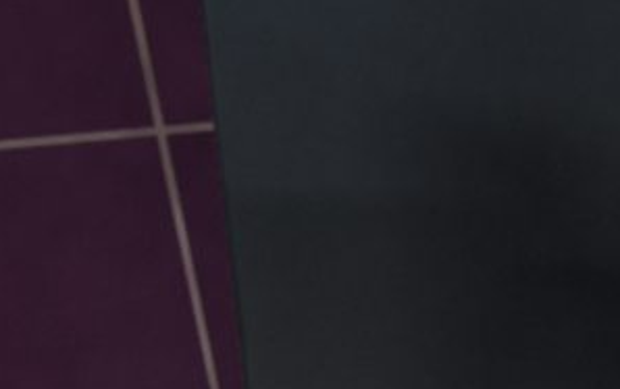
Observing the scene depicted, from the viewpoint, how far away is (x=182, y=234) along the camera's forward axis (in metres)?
0.544

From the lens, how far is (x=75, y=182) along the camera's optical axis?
1.761 ft

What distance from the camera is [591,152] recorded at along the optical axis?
23.8cm

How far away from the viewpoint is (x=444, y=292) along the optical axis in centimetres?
25.7

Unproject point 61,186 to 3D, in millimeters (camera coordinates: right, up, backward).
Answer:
(-115, 4, -538)

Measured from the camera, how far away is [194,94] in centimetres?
51.1

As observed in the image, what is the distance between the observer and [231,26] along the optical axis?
0.232 metres

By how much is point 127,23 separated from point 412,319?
0.276 meters

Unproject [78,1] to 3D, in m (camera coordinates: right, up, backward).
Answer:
(-0.098, 0.082, -0.495)

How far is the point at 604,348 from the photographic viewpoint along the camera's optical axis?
26.0cm

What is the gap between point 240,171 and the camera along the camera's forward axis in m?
0.247

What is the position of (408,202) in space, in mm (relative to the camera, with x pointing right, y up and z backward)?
(21, -2, -247)

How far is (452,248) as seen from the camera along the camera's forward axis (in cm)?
25.1

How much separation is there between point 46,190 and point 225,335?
11.1 cm
